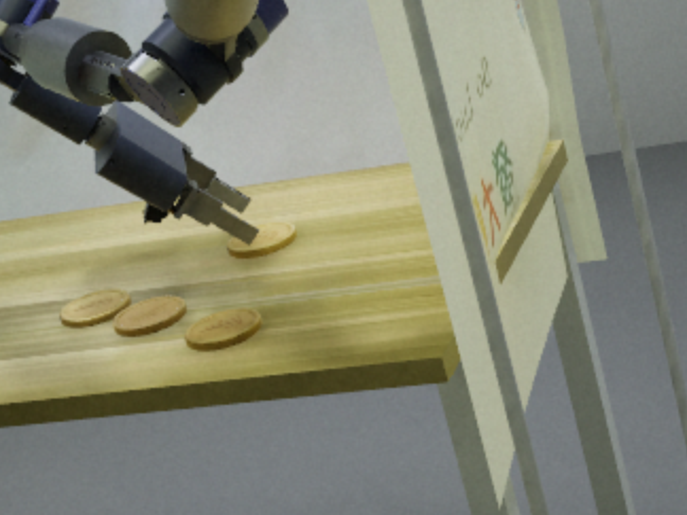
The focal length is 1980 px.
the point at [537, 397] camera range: 3.30 metres
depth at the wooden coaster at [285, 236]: 2.09 metres
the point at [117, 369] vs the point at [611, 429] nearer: the point at [117, 369]
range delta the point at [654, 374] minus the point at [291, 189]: 1.02 metres
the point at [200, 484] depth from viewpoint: 3.32 metres
